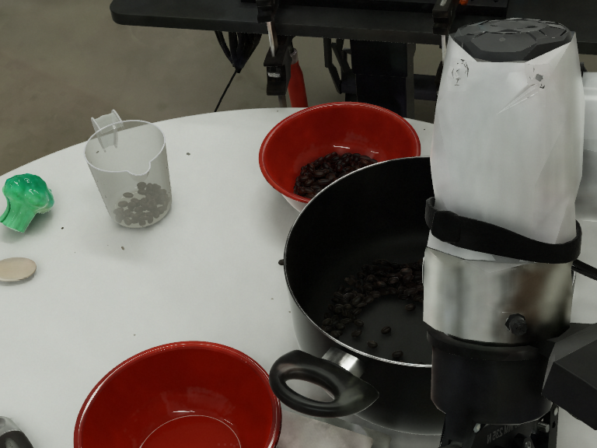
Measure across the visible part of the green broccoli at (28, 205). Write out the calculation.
Physical span ≈ 5.4 cm
Endpoints: (27, 226), (31, 174)
Apparent span = √((31 - 27)² + (226 - 174)²) = 52 px
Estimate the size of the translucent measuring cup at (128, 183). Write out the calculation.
Physical span ≈ 11.1 cm
Endpoints: (121, 119), (134, 227)
Apparent span = √((134 - 121)² + (227 - 119)²) = 109 px
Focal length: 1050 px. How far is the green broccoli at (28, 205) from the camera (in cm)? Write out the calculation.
Distance from the camera = focal length × physical span / apparent span = 1050 × 5.4 / 52 = 109.0 cm
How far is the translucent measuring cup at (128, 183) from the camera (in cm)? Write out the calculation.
Distance from the camera = focal length × physical span / apparent span = 1050 × 11.1 / 109 = 106.9 cm
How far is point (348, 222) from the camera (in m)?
0.99
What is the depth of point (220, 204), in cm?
110.1
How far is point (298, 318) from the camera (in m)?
0.86
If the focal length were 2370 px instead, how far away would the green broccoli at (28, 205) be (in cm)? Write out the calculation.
Distance from the camera = focal length × physical span / apparent span = 2370 × 5.4 / 52 = 246.1 cm
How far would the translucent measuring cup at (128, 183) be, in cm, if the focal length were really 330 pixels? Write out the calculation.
Distance from the camera = focal length × physical span / apparent span = 330 × 11.1 / 109 = 33.6 cm
